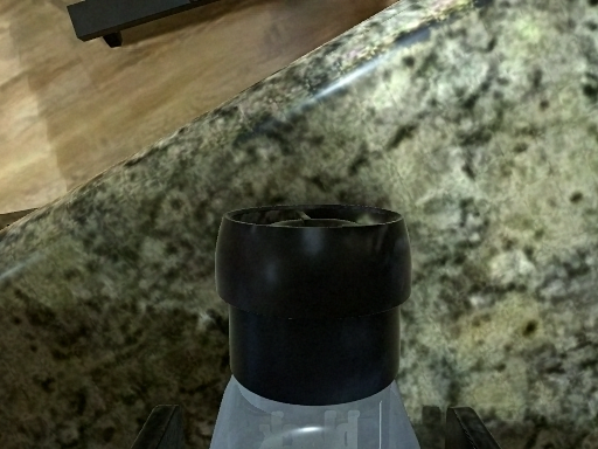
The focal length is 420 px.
Q: What depth would a depth sensor at the camera report for pixel (x=133, y=160)? Round it.
A: 0.15 m
Q: Any idea how far pixel (x=419, y=128) is from pixel (x=442, y=209)? Round it.
A: 0.03 m
Q: Give me the range from the camera to pixel (x=474, y=190). Round it.
A: 0.14 m
Q: Please report the distance between the lens and pixel (x=301, y=221). Round it.
A: 0.12 m
Q: How far away does pixel (x=419, y=128) sit from the point where this was shot? Round it.
A: 0.14 m
